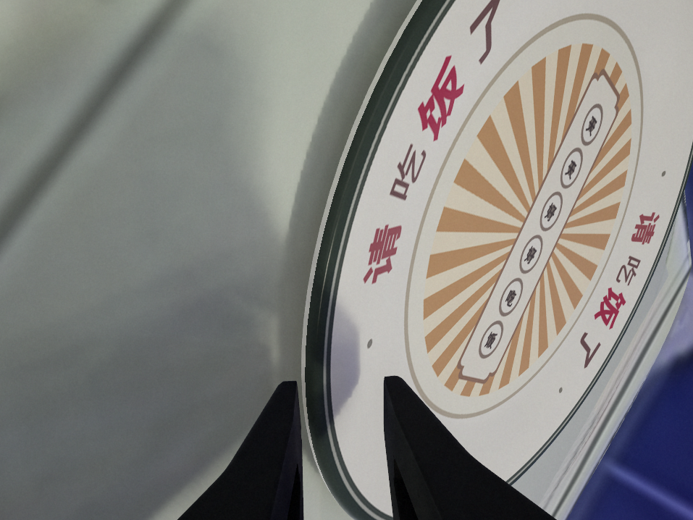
Q: camera to the spot at (464, 104) distance pls
a) 12.9 cm
b) 28.1 cm
A: a
Q: Distance of the spot at (345, 311) from the lens?
a) 23.3 cm
b) 11.7 cm
A: b
Q: Can you see whether the spot at (603, 241) or the spot at (534, 233) is farther from the camera?
a) the spot at (534, 233)
b) the spot at (603, 241)
A: b
Q: Distance of the spot at (493, 468) from the lens?
a) 19.9 cm
b) 10.2 cm
A: a
Q: How far away does the spot at (661, 27) sit from the point where this was shot?
a) 17.8 cm
b) 9.6 cm
A: a
